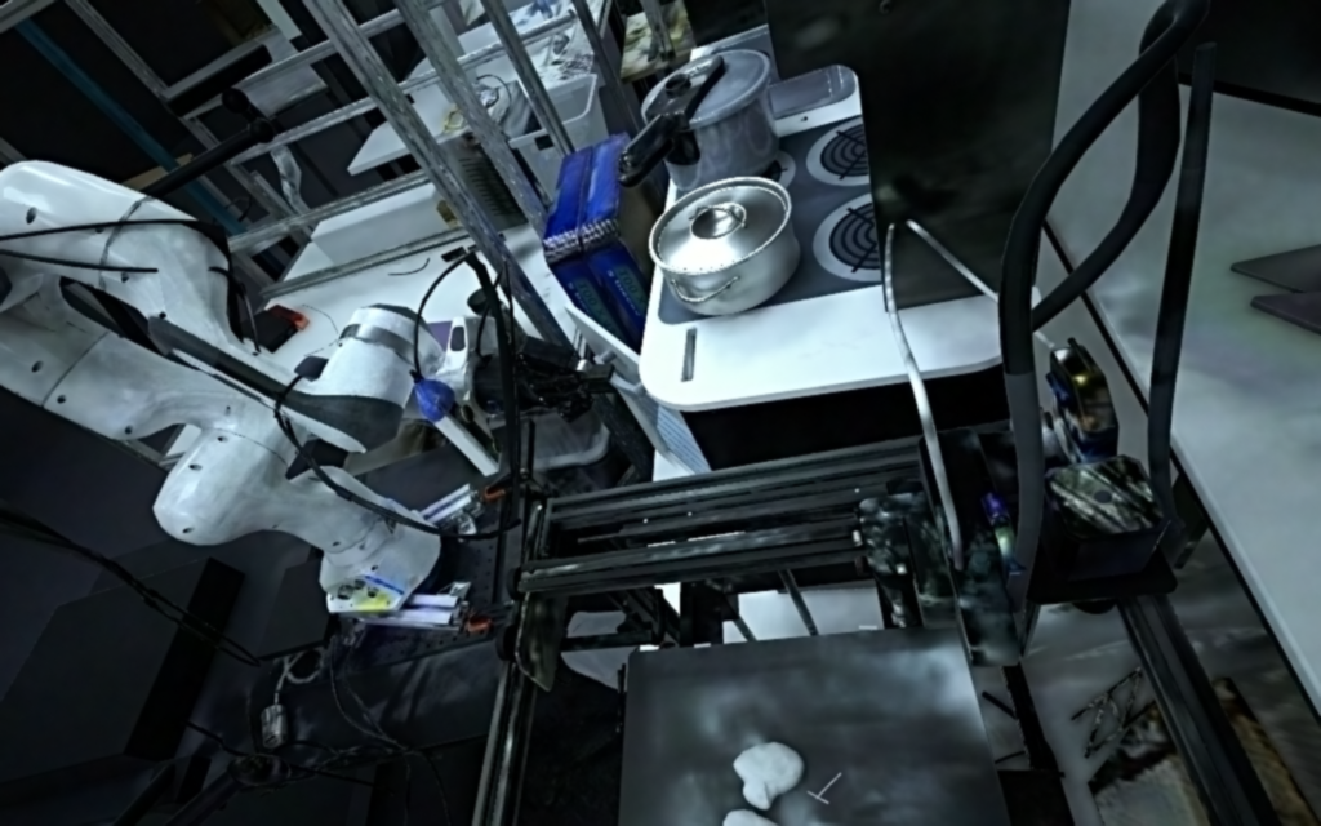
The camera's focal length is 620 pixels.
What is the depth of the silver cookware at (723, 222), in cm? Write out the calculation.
True size ≈ 12.0 cm
Edges: (652, 258), (787, 191)
Size in the image = sqrt((787 - 652)^2 + (258 - 191)^2) = 151 px
Depth = focal length * true size / size in the image = 620 * 12.0 / 151 = 49.3 cm
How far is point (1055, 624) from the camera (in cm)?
75.1
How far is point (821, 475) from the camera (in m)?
0.437
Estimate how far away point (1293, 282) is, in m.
0.403
